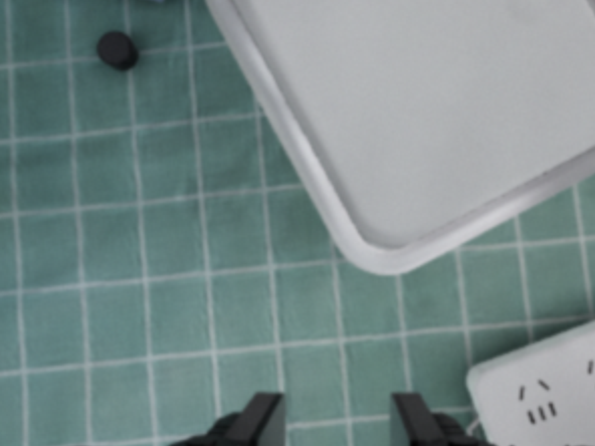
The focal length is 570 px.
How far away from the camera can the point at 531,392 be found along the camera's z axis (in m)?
0.315

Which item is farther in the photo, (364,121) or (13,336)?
(13,336)

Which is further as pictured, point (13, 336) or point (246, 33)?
point (13, 336)

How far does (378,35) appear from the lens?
0.700 ft

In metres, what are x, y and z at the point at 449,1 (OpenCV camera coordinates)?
(0.059, -0.086, 0.212)

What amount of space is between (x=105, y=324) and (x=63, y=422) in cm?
6.3

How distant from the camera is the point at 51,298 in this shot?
1.203 feet

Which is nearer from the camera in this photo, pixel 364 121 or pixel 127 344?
pixel 364 121

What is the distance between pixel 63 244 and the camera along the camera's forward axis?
368 millimetres

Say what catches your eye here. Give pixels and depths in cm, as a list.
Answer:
- small black cap (125,59): 35.7 cm

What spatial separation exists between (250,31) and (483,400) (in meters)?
0.235

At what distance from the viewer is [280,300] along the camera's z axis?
355 mm

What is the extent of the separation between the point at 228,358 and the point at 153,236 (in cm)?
8.8

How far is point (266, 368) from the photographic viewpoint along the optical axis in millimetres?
354

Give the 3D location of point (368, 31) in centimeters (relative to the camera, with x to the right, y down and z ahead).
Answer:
(2.8, -7.4, 21.4)

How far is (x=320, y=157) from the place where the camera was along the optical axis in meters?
0.213

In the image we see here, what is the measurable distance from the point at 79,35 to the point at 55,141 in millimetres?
70

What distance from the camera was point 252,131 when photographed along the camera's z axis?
362mm
